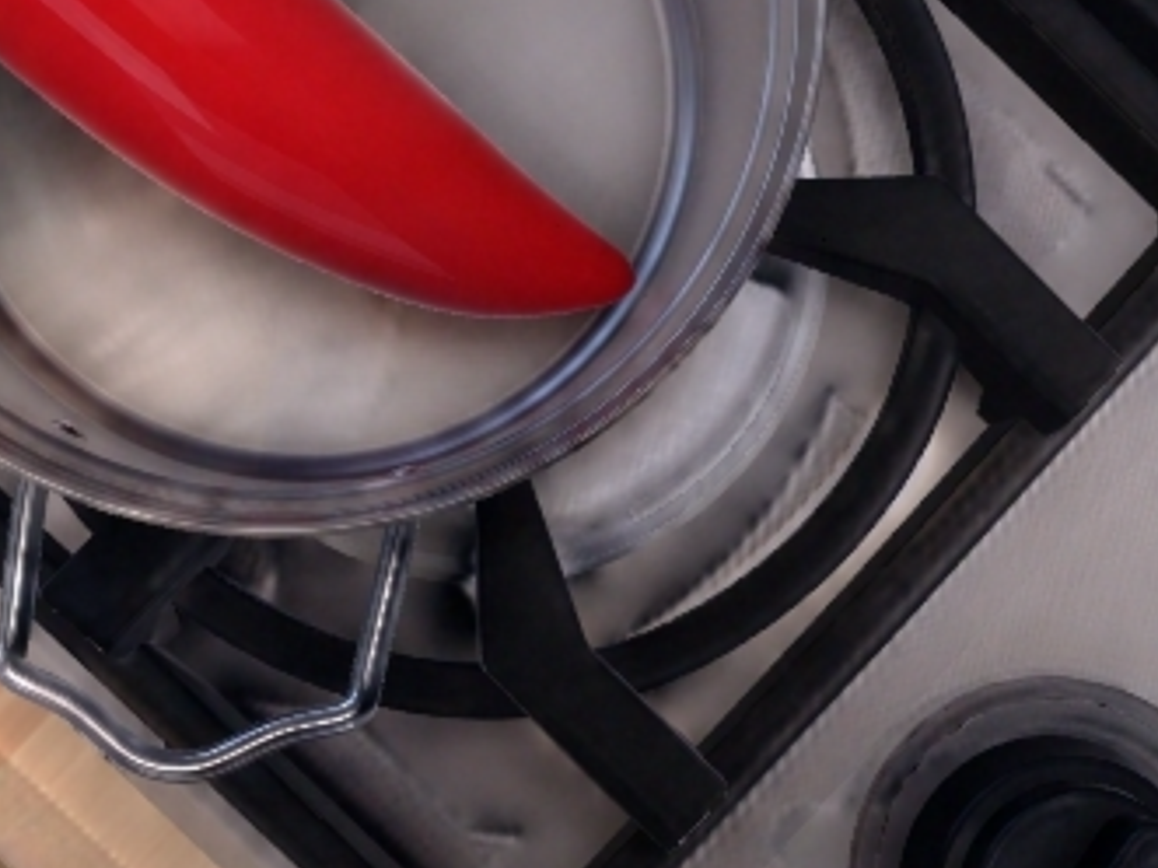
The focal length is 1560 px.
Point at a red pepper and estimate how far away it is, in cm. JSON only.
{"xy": [166, 85], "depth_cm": 13.5}
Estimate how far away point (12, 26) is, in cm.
13.4
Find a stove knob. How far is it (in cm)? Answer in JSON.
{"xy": [1054, 859], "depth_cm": 17.4}
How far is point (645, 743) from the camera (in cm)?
16.8
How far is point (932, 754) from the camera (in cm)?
18.7
